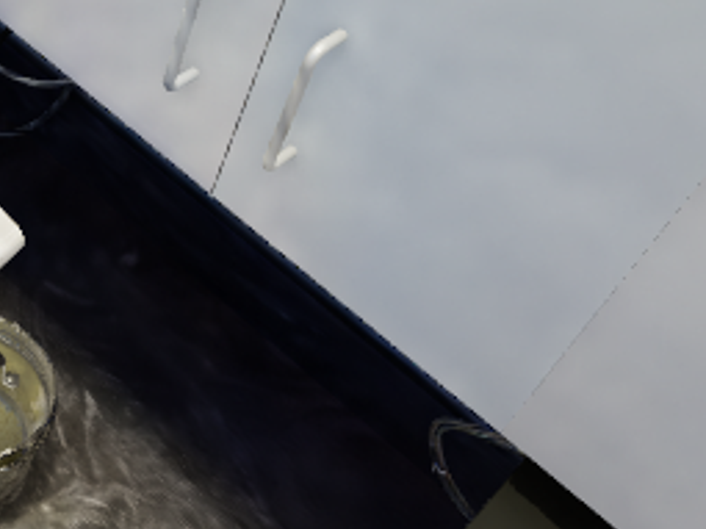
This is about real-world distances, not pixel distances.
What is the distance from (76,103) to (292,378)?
1.304 feet

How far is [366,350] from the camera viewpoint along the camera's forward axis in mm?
1352

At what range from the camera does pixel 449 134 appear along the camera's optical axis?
75.9 cm

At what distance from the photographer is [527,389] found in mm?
821

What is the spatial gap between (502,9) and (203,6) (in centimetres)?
21.7

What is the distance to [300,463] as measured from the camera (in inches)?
52.93

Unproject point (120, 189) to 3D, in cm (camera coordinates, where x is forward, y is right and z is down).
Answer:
(146.2, -27.0, -8.7)

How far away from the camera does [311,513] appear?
1.309 metres

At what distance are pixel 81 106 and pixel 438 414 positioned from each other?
52.9 centimetres

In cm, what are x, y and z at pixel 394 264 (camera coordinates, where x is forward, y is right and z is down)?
(83.5, 2.7, 0.0)

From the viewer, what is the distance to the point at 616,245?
28.77 inches

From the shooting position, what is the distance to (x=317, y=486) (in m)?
1.334

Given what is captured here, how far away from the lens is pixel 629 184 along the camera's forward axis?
707 mm

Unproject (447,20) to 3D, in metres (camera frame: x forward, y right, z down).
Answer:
(0.723, 0.052, -0.136)

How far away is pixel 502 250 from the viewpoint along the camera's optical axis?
779 mm

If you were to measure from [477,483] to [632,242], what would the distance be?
0.675 m

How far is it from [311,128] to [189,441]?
0.582m

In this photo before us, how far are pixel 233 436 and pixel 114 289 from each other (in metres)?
0.221
